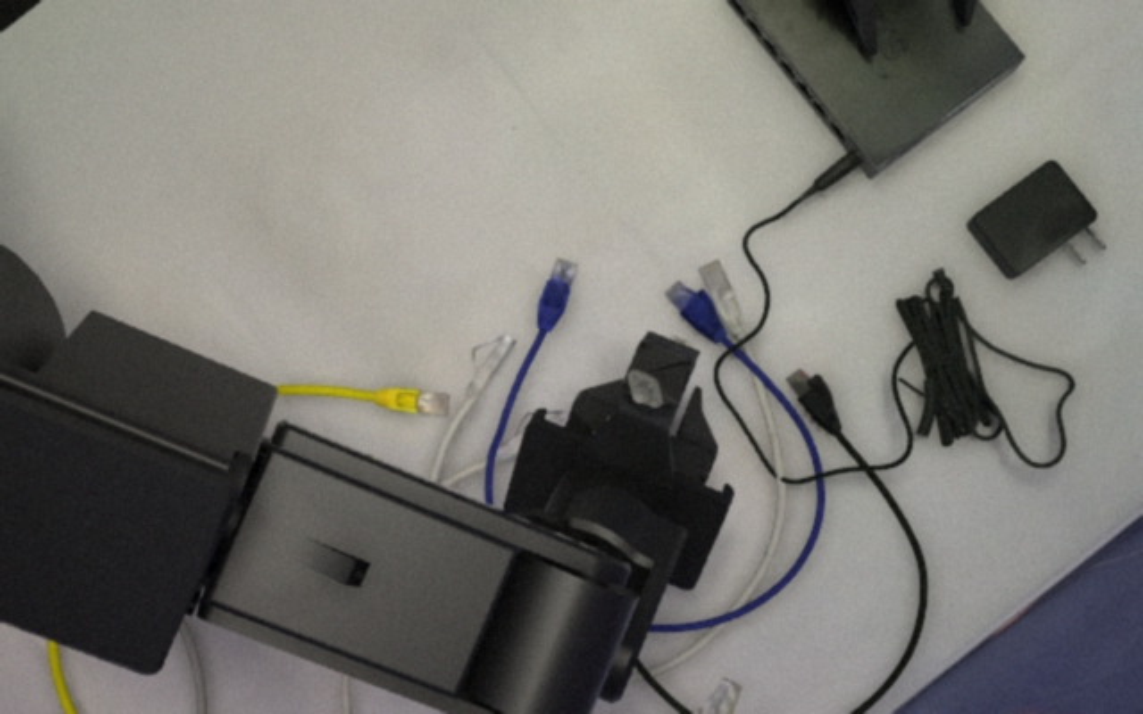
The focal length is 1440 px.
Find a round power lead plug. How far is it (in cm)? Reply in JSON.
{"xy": [817, 186], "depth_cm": 76.1}
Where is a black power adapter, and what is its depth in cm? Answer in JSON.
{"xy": [1034, 234], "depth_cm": 74.5}
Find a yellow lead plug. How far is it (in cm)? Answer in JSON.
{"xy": [411, 402], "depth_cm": 76.7}
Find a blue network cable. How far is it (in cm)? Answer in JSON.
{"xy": [818, 482], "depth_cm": 75.4}
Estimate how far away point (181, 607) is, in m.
0.485
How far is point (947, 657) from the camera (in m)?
0.747
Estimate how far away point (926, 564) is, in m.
0.753
